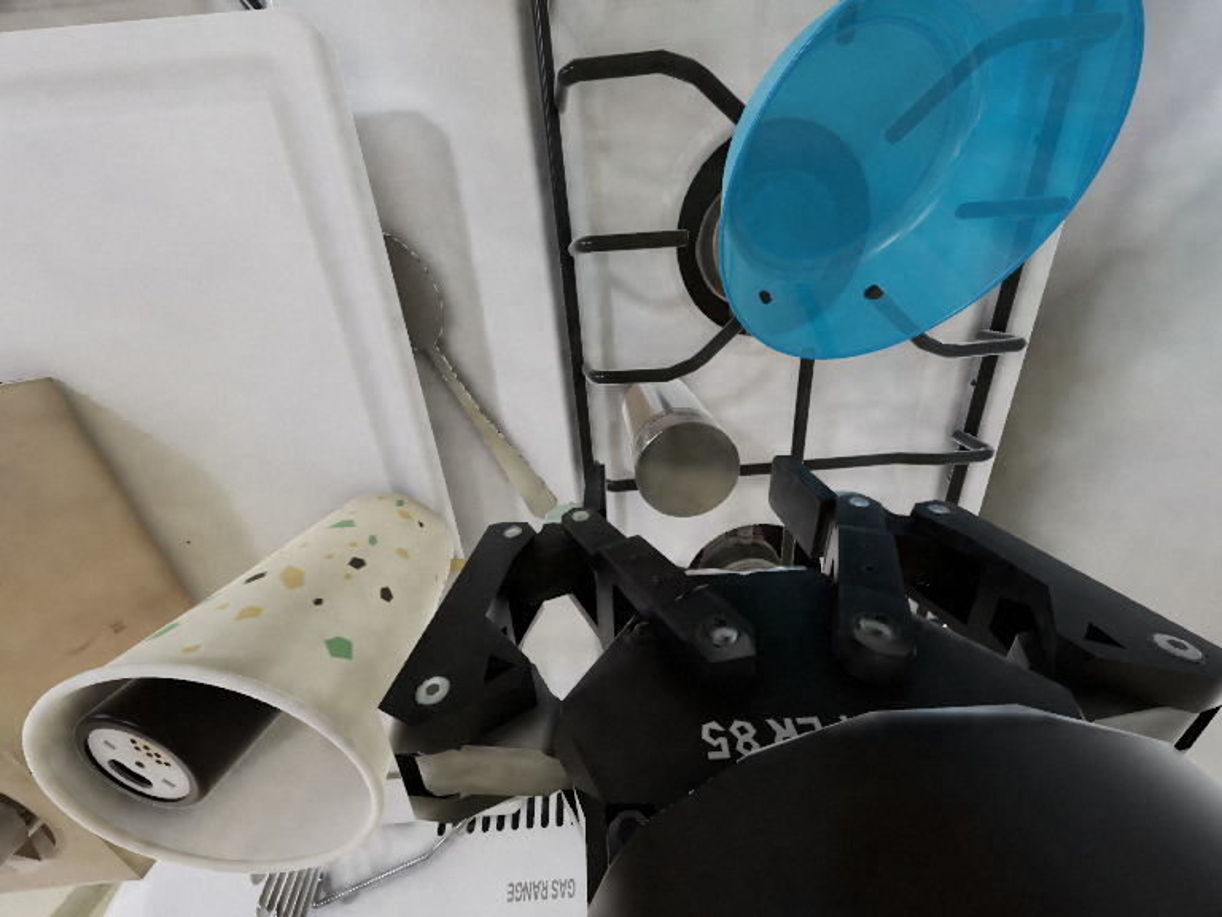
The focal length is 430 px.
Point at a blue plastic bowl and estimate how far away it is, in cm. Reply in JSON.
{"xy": [899, 99], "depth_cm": 15.6}
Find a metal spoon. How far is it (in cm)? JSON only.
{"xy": [409, 268], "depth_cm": 20.2}
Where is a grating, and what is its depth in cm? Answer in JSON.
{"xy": [599, 70], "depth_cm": 15.7}
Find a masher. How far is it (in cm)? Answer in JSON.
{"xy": [320, 874], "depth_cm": 29.5}
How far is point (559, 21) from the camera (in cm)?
18.3
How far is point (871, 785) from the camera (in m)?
0.035
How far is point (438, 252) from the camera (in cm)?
20.4
